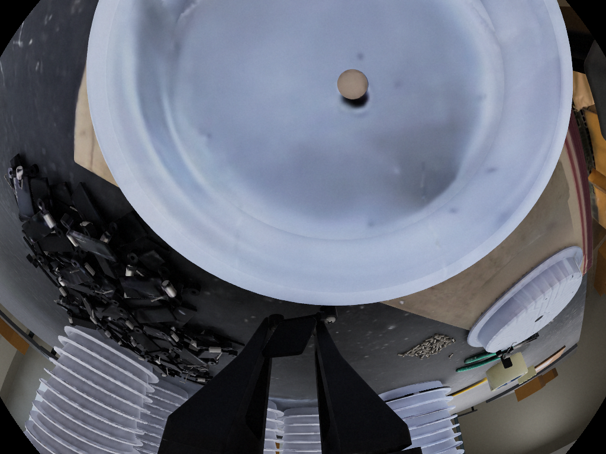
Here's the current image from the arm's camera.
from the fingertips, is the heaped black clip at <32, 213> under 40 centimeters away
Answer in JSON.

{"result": true}

